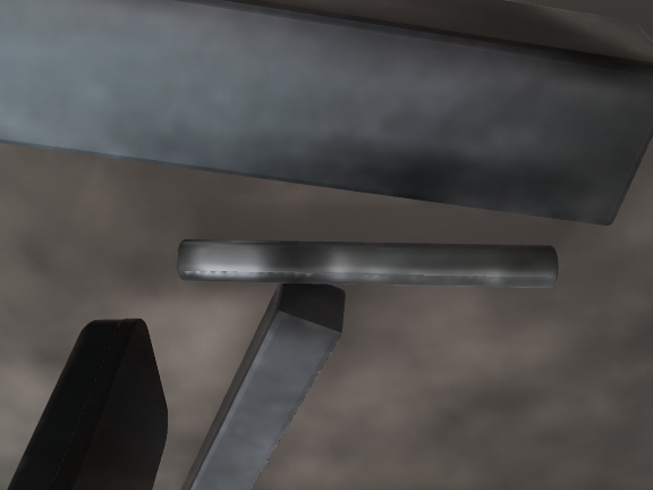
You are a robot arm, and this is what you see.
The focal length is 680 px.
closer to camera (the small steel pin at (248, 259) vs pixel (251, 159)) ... pixel (251, 159)
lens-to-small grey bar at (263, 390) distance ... 11.0 cm
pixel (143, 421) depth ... 8.4 cm
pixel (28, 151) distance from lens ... 10.0 cm
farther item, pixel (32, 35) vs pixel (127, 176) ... pixel (127, 176)
